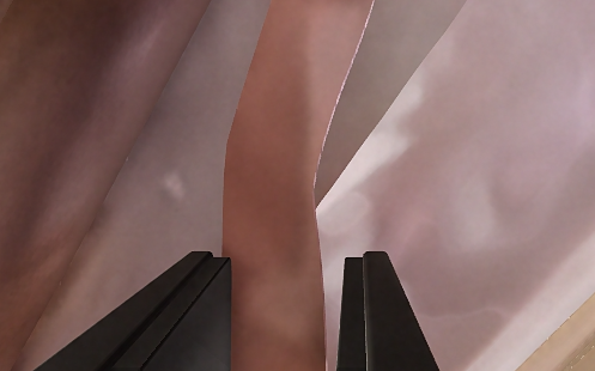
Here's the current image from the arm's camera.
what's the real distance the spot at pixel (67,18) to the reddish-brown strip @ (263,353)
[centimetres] approx 8.5 cm
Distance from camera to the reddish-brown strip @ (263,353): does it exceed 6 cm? yes
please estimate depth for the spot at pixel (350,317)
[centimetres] I'd estimate 6.7 cm.
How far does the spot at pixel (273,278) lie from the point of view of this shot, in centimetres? Close to 9.5 cm.
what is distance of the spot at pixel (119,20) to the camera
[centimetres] 14.5 cm from the camera.
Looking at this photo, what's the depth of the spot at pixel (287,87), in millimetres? That's 94 mm.
